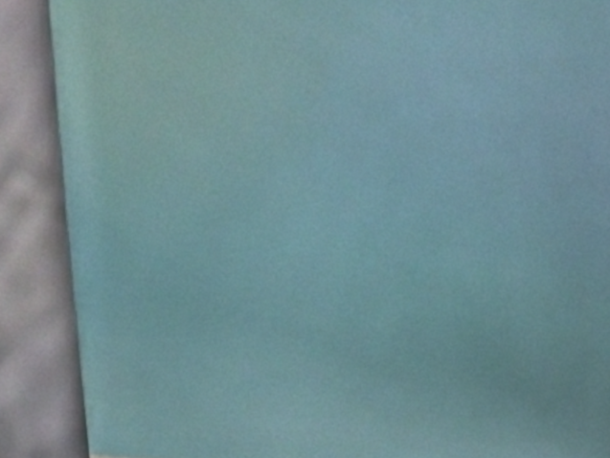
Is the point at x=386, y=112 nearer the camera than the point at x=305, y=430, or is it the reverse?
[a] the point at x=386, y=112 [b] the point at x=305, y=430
a

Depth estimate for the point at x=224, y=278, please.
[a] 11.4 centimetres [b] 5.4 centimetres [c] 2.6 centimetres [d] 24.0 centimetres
a

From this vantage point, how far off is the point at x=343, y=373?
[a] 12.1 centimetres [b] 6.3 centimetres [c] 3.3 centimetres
a

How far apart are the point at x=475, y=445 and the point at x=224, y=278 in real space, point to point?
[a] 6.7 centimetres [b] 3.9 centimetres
b

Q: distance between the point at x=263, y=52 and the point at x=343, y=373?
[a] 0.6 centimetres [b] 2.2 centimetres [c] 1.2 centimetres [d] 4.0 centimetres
d

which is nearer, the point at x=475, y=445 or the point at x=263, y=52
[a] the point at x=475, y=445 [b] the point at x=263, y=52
b

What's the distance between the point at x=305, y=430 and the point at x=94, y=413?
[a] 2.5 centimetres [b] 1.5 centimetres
a

